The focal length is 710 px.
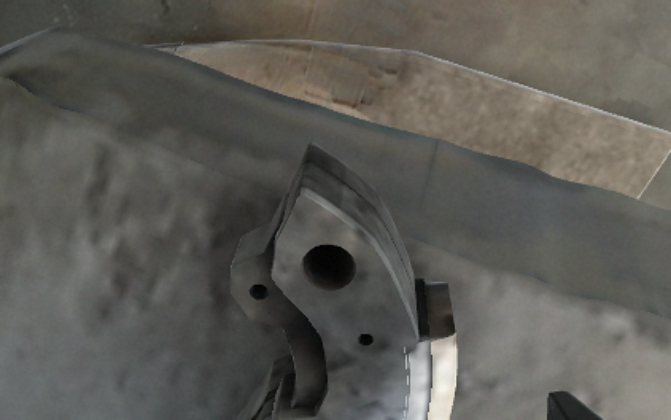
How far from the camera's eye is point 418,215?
0.138 meters

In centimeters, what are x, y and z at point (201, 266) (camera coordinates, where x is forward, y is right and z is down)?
(13.9, -2.5, 1.1)

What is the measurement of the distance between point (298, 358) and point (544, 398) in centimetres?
5.7

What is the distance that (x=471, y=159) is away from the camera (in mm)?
156

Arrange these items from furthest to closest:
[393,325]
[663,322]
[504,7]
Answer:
1. [504,7]
2. [663,322]
3. [393,325]

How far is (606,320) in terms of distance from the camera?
13.6 cm

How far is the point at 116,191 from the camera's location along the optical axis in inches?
5.26

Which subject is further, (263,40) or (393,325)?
(263,40)

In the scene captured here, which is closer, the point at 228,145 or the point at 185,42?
the point at 228,145

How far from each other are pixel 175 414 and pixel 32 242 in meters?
0.047

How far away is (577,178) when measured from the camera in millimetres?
614

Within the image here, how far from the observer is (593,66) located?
596 millimetres

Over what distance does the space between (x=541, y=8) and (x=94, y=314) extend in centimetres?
51.6

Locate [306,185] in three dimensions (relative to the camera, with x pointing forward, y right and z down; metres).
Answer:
(0.105, -0.004, -0.004)

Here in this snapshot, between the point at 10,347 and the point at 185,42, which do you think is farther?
the point at 185,42

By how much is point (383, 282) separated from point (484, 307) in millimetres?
35

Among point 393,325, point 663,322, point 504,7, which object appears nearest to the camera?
point 393,325

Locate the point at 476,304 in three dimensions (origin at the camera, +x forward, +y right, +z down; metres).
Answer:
(0.136, 0.027, 0.018)

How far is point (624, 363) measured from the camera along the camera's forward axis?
0.139 metres

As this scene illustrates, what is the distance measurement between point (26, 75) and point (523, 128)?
1.676ft

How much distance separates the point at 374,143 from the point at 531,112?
18.47 inches

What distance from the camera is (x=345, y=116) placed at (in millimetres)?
156

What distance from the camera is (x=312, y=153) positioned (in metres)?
0.116
